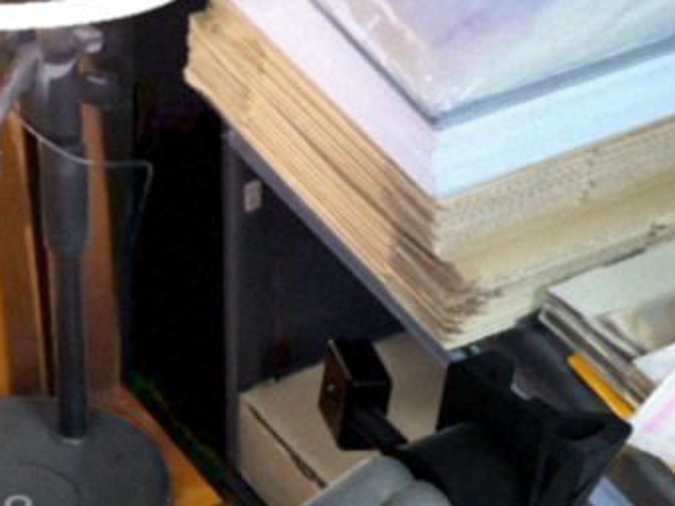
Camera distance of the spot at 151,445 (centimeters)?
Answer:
242
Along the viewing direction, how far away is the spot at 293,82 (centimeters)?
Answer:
214
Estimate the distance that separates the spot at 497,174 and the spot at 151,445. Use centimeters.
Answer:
44
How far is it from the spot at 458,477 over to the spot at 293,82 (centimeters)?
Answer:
40
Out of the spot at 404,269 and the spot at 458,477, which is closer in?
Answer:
spot at 458,477
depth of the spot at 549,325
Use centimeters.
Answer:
207
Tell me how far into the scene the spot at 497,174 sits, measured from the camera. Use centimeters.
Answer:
206
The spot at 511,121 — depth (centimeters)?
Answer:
205
